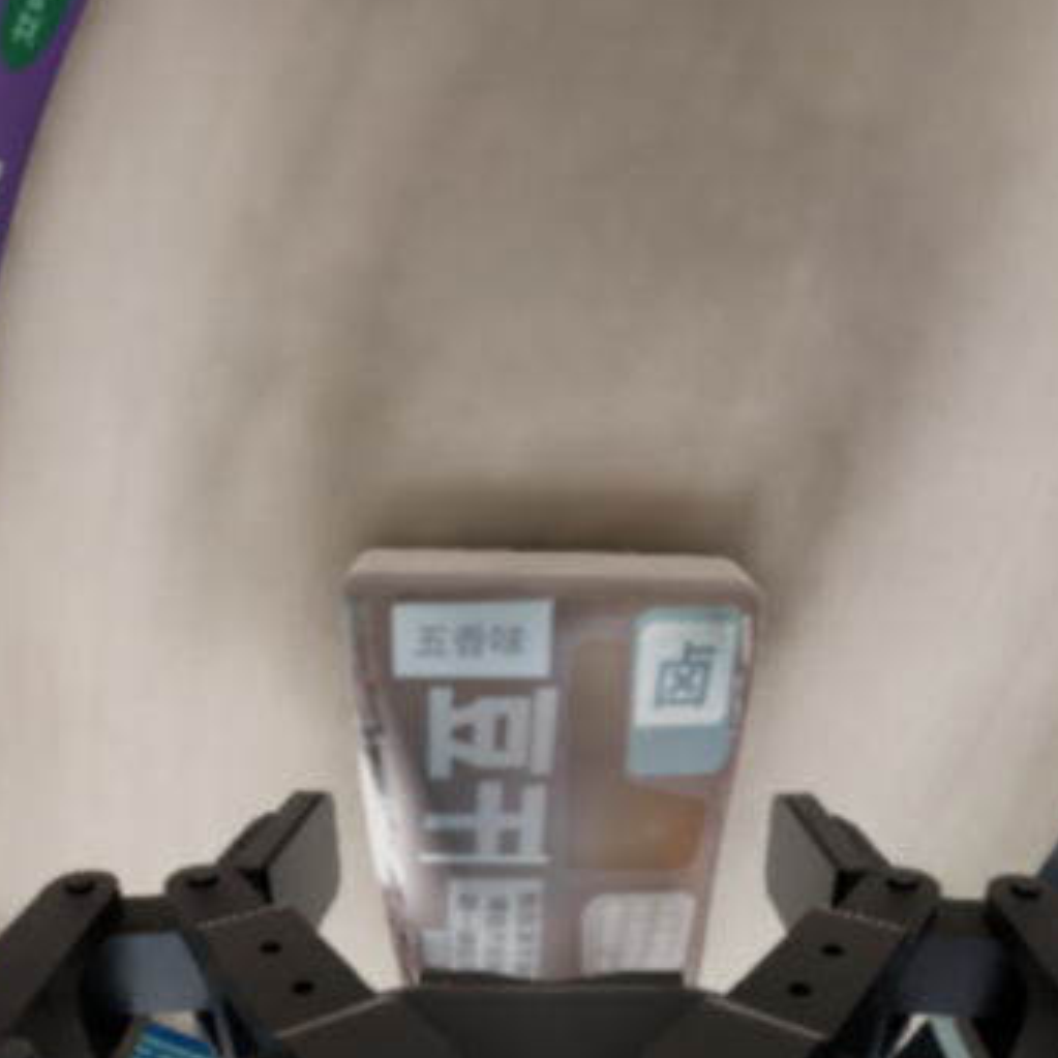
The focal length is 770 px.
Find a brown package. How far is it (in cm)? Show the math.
Position in the image: (544, 671)
Endpoints: (360, 767), (738, 767)
Apparent span = 738 - 360 = 378 px
True span ~ 8.0 cm
Distance = focal length * true span / apparent span = 770 * 8.0 / 378 = 16.3 cm
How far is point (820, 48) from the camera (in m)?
0.12
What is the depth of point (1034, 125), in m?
0.12
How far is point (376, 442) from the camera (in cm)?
15.6
